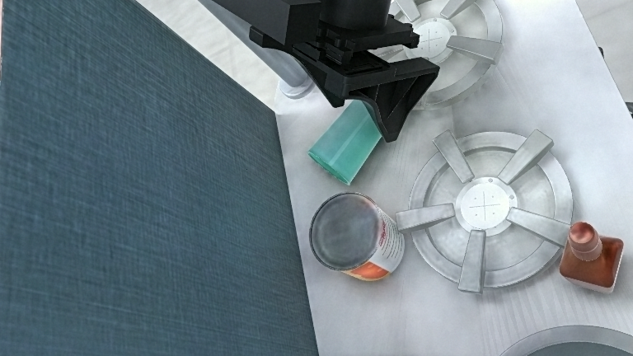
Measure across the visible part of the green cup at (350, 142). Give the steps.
True size ≈ 4.3 cm
Edge pixels: (331, 125), (367, 157)
Size in pixels = √((367 − 331)² + (157 − 125)²) = 48 px
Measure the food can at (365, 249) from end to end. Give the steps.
True size ≈ 8.0 cm
Edge pixels: (320, 206), (390, 273)
Size in pixels = √((390 − 320)² + (273 − 206)²) = 97 px
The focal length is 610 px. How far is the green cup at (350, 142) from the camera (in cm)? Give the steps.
Depth = focal length × true size ÷ size in pixels = 610 × 4.3 ÷ 48 = 54.6 cm
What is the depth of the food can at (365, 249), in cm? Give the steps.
Depth = focal length × true size ÷ size in pixels = 610 × 8.0 ÷ 97 = 50.3 cm
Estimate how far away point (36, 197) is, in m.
0.305
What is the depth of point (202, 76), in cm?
51.2
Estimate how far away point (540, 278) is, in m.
0.456
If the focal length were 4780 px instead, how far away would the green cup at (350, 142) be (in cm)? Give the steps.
Depth = focal length × true size ÷ size in pixels = 4780 × 4.3 ÷ 48 = 428.2 cm
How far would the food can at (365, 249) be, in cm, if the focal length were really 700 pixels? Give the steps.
Depth = focal length × true size ÷ size in pixels = 700 × 8.0 ÷ 97 = 57.7 cm
